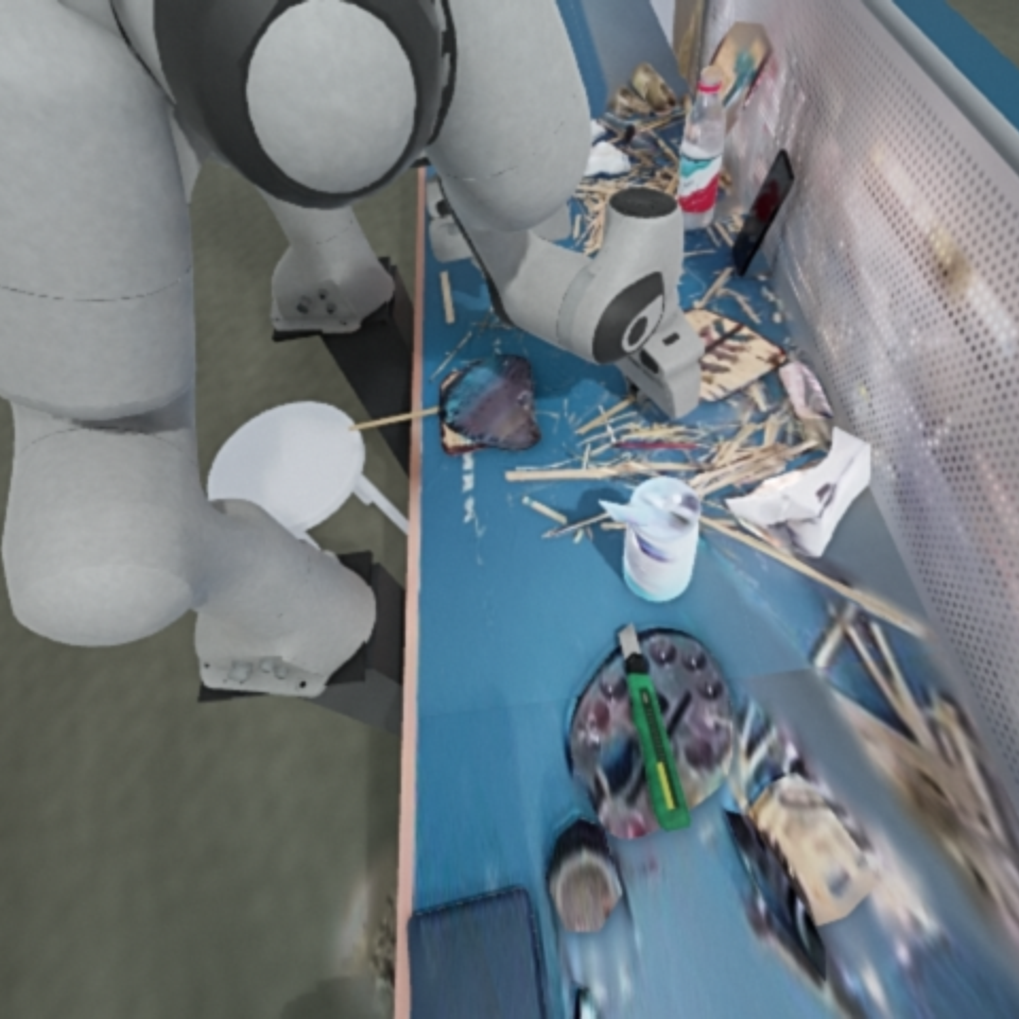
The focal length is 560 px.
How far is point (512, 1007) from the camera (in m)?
0.49
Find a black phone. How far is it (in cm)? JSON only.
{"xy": [748, 236], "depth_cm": 88.3}
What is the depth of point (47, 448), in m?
0.37
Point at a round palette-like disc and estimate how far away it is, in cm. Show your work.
Location: (703, 727)
Edge pixels: (662, 721), (730, 700)
Size in pixels = sqrt((730 - 662)**2 + (721 - 700)**2) = 71 px
Real size ~ 7.5 cm
Distance = focal length * real size / size in pixels = 560 * 7.5 / 71 = 59.2 cm
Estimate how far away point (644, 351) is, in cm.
65.9
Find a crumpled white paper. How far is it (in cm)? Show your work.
Location: (786, 508)
Edge pixels: (760, 535), (870, 462)
Size in pixels = sqrt((870 - 760)**2 + (535 - 462)**2) = 132 px
Real size ~ 15.8 cm
Distance = focal length * real size / size in pixels = 560 * 15.8 / 132 = 67.0 cm
